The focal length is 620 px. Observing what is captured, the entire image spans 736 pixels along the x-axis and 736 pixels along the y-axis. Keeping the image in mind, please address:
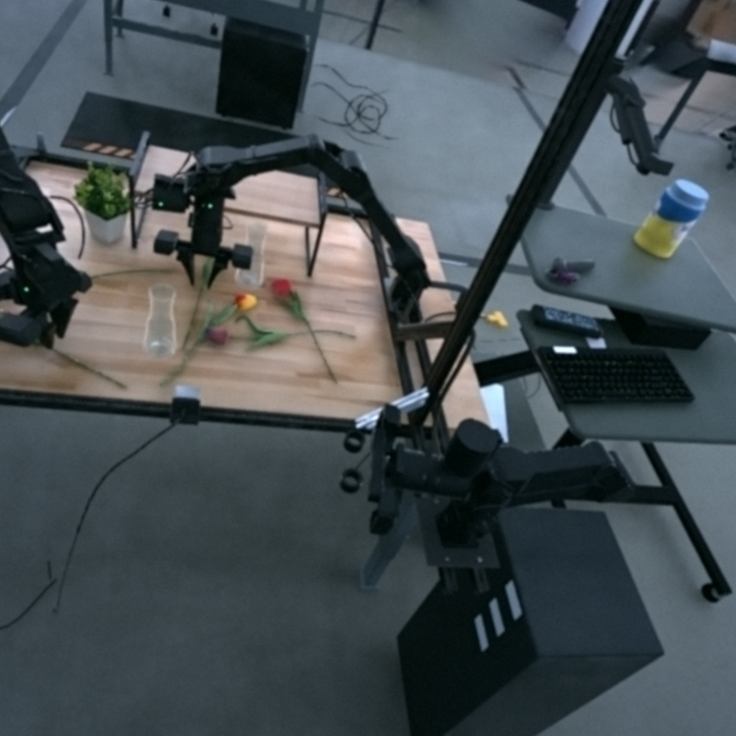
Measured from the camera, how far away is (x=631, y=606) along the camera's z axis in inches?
45.24

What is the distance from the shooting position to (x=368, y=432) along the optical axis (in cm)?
117.7

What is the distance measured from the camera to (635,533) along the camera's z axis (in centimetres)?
224.0

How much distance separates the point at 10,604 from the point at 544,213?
1.701 meters

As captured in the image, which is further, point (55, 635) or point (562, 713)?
point (55, 635)

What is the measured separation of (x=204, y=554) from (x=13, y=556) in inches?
19.16

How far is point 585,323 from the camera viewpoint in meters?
1.450

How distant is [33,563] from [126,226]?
0.922m

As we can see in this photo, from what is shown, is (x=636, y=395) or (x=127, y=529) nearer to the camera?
(x=636, y=395)

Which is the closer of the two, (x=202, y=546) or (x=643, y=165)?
(x=643, y=165)

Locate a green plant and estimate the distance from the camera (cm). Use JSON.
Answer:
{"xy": [114, 207], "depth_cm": 125.6}

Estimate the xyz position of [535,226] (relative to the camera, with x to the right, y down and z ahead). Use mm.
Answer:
(435, -366, 1600)

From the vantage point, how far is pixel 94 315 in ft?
3.864

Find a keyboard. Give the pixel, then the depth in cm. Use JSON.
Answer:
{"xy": [618, 365], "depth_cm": 136.3}

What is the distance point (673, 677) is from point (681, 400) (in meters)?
1.036

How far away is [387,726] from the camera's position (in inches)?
61.61

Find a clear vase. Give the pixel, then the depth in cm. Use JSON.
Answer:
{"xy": [157, 331], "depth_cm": 109.8}

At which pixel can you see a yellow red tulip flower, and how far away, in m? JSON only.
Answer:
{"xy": [241, 302], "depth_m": 1.282}

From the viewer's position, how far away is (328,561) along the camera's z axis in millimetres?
1840

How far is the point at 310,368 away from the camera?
1235 mm

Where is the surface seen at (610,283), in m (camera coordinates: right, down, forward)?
(0.586, -0.206, 1.496)
